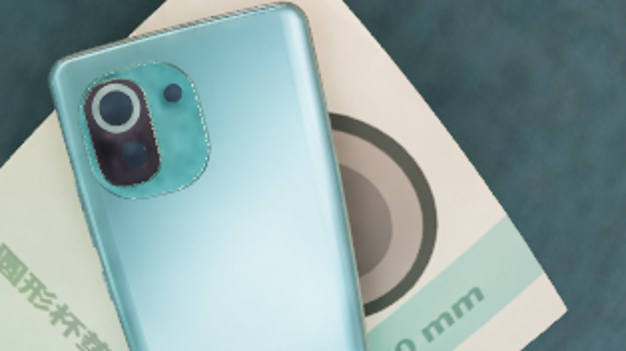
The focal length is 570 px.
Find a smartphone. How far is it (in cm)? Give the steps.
Pixel: (256, 260)
Opposite edges: (107, 291), (350, 237)
Apparent size = √((350 - 107)² + (291 - 237)²) = 249 px
Physical size ≈ 7.3 cm
Distance from the camera = focal length · physical size / apparent size = 570 · 7.3 / 249 = 16.7 cm
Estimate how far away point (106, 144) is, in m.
0.154
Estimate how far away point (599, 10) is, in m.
0.234
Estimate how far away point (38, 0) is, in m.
0.245
